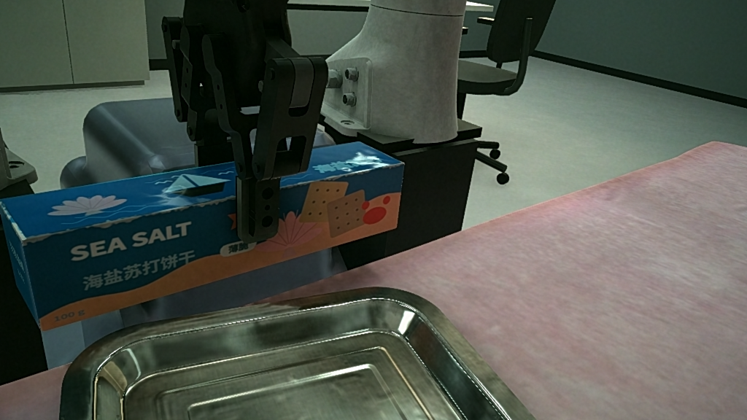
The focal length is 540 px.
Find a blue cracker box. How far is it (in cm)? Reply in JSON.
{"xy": [109, 231], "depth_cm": 24.6}
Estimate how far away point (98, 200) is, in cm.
26.2
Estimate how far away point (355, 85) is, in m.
0.642
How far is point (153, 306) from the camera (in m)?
0.499
